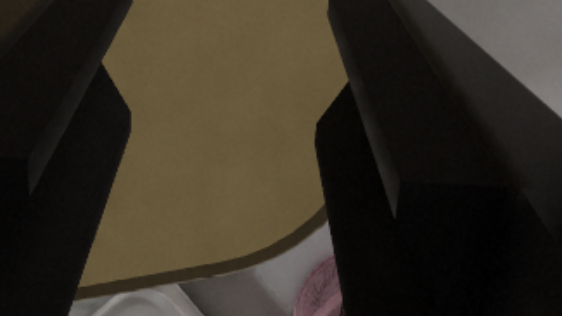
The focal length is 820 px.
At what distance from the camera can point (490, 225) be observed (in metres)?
0.06

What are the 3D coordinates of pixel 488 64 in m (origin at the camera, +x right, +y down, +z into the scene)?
(0.020, -0.009, 0.079)

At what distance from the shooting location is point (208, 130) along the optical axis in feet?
0.65

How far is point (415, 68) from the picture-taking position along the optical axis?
0.261ft

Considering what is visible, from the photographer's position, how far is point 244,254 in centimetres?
20.1

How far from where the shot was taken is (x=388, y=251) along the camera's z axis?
0.245 ft

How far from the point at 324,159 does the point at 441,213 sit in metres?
0.04

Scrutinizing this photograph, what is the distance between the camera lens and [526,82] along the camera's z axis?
46.4 centimetres

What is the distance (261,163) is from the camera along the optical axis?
0.653 ft

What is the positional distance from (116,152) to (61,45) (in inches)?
0.97

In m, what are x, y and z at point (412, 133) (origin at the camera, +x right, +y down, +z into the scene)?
(0.010, -0.002, 0.065)

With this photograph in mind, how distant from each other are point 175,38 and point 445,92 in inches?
5.13

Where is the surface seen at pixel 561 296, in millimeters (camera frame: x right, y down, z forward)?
(16, 8, 48)

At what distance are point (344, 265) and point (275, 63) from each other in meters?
0.12

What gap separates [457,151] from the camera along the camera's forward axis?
62 millimetres

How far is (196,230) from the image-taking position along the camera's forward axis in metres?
0.20
